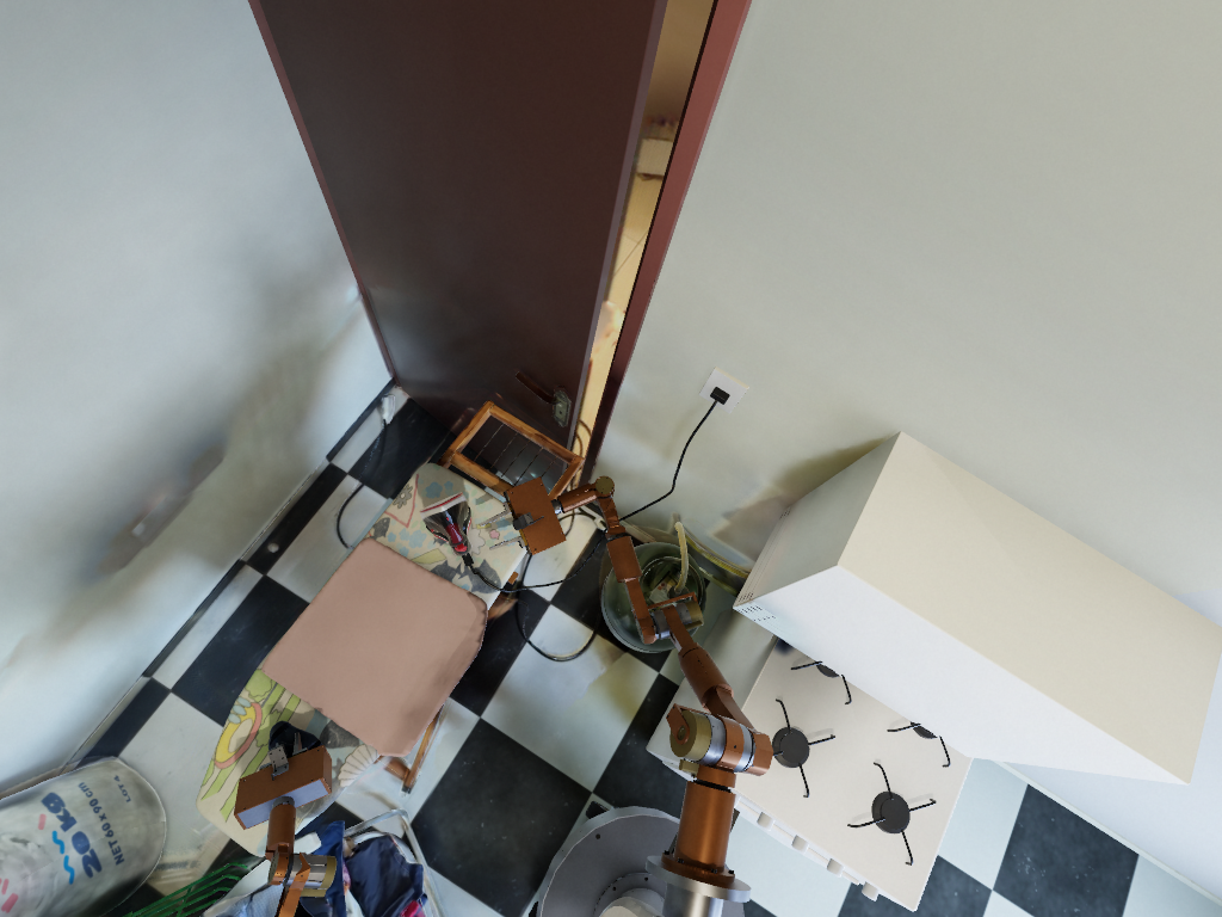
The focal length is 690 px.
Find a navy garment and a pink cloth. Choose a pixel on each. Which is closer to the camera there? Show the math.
Navy garment: pixel (372, 857), depth ≈ 178.2 cm
Pink cloth: pixel (413, 647), depth ≈ 153.7 cm
Compare the depths: 153.7 < 178.2
Answer: pink cloth
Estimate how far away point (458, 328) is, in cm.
165.7
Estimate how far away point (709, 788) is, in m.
1.106
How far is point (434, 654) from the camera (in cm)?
153.8
